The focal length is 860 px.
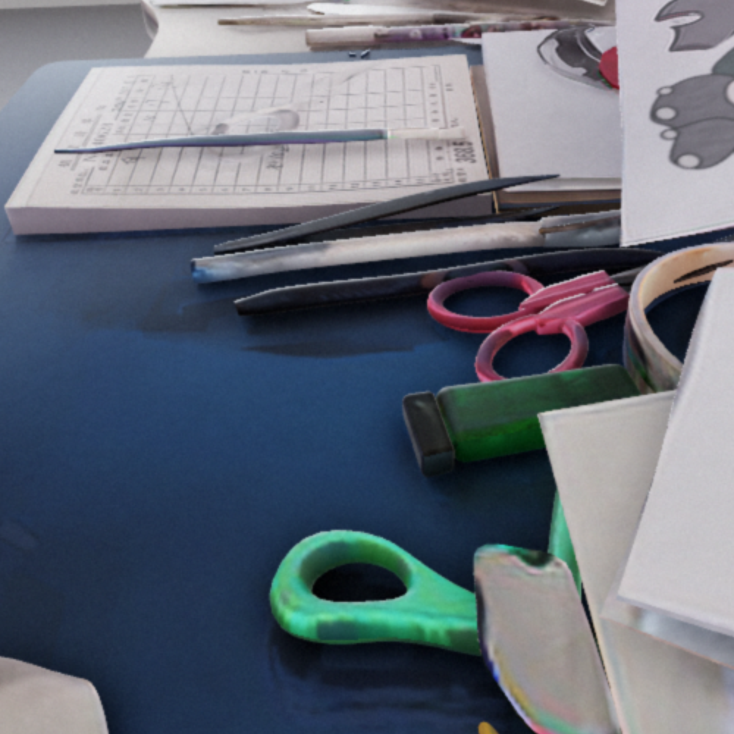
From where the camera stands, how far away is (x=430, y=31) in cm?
42.8

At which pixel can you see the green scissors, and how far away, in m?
(452, 609), 0.180 m

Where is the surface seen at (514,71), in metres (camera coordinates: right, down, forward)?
(0.065, -0.130, 0.385)

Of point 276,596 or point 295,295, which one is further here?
point 295,295

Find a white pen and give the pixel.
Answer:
(264, 262)

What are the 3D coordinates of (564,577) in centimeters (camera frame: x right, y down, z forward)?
(4.1, 4.4, 18.2)

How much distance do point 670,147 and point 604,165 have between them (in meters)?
0.067

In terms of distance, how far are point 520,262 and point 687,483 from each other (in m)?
0.144

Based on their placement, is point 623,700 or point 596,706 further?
point 596,706

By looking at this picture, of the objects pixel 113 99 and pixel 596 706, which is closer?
pixel 596 706

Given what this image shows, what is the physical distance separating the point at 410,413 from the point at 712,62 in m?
0.145

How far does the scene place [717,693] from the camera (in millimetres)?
138

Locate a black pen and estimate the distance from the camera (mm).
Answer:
(538, 263), 274 mm

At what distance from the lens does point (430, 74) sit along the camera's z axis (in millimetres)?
381

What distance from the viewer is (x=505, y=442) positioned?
0.216 meters

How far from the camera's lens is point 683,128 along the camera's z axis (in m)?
0.251

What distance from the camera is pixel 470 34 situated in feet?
1.403

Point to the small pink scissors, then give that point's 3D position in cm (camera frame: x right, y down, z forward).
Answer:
[554, 300], at (5.6, -2.0, 25.9)

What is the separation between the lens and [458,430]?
0.710ft

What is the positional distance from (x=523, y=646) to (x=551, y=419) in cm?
4.6

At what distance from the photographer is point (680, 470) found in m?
0.142
